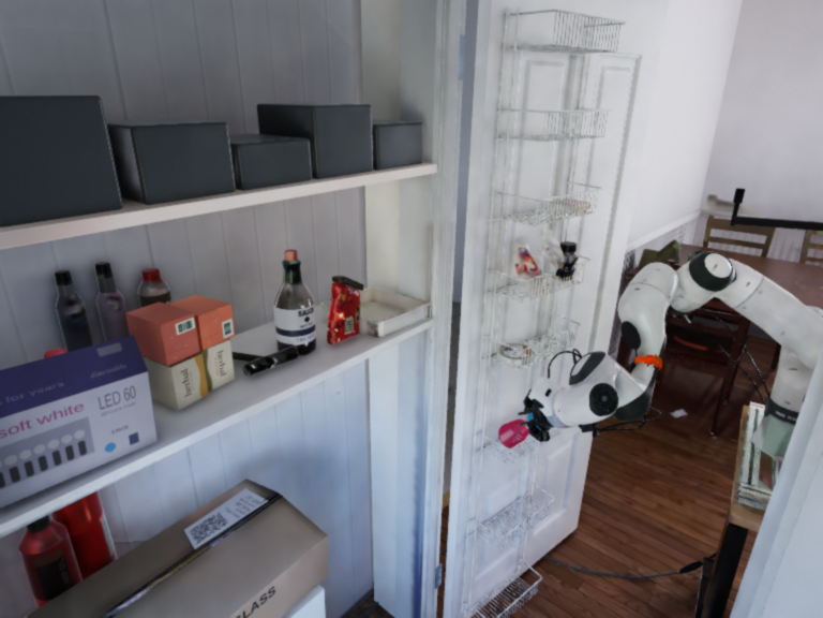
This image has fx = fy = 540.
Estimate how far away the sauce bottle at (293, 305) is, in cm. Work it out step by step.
Actual size ≈ 21.4 cm
Edge pixels: (291, 249), (296, 348)
Size in the image = √((296 − 291)² + (348 − 249)²) = 99 px
Depth = focal length × actual size / size in the image = 540 × 21.4 / 99 = 116.7 cm
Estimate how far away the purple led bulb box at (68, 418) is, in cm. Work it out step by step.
Actual size ≈ 18.4 cm
Edge pixels: (52, 356), (83, 473)
Size in the image = √((83 − 52)² + (473 − 356)²) = 121 px
Depth = focal length × actual size / size in the image = 540 × 18.4 / 121 = 82.1 cm
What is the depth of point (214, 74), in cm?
108.6
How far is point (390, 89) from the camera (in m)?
1.277
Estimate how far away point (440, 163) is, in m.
1.237
